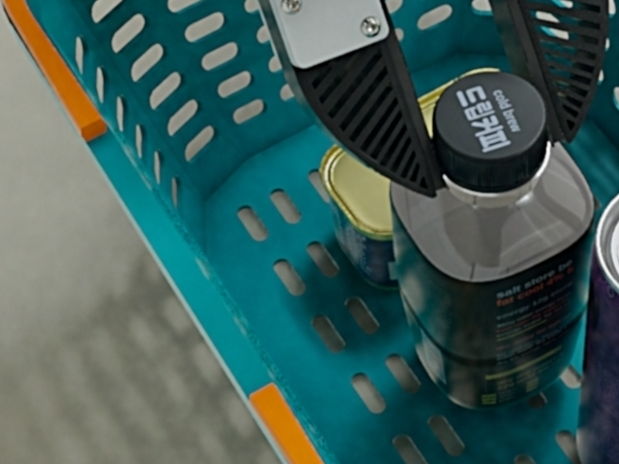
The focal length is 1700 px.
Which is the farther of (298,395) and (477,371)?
(298,395)

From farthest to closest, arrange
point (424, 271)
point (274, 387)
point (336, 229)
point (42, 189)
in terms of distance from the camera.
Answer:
point (42, 189), point (336, 229), point (424, 271), point (274, 387)

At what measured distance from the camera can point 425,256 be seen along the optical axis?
23.62 inches

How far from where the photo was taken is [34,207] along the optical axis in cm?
78.4

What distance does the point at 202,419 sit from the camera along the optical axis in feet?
2.347

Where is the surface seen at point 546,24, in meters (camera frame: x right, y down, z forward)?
(0.081, -0.071, 0.576)

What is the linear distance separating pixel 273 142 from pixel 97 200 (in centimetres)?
8.6

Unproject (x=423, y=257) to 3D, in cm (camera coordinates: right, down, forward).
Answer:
(4.0, 0.9, 60.1)

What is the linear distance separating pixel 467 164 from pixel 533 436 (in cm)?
17.2

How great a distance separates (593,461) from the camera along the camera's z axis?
2.172 ft

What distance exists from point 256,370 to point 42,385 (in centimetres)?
21.4

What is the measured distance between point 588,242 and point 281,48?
13.3 cm

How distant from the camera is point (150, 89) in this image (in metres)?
0.722

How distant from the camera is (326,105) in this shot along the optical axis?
0.565 m

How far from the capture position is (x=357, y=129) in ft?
1.886

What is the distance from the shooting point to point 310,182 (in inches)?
30.46
